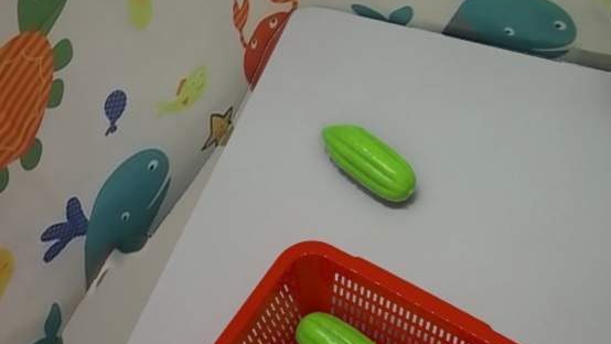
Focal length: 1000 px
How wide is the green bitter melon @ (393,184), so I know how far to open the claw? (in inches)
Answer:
My estimate is 2.0 in.
